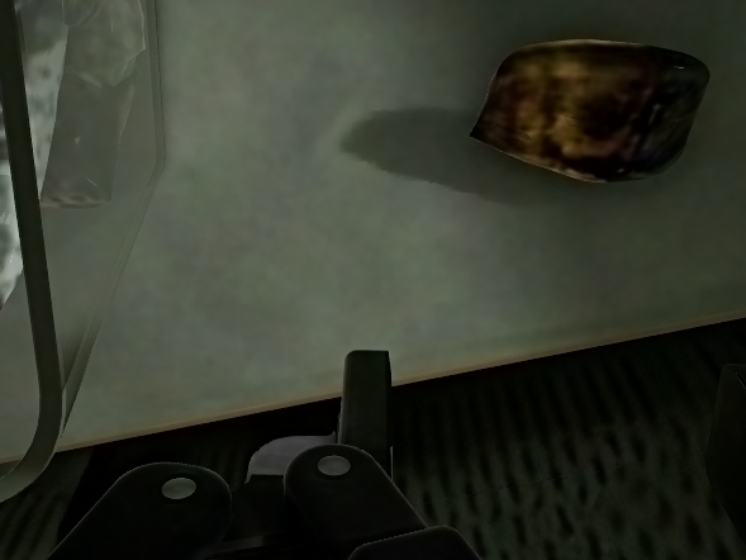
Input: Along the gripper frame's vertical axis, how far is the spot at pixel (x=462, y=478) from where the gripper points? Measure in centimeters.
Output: down by 14
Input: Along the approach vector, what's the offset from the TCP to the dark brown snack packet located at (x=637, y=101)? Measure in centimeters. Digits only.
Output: 9
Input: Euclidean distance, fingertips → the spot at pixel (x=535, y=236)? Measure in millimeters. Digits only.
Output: 135
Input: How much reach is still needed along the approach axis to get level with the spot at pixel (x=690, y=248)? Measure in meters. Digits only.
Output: 0.13
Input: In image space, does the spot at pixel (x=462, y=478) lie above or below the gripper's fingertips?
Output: Below
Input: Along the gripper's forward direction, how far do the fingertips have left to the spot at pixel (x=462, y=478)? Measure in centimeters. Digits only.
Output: 20
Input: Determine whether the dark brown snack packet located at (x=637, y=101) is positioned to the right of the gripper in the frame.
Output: Yep
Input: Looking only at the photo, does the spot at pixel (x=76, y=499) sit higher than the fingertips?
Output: Nope
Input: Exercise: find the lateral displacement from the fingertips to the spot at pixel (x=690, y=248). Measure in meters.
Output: right by 0.07
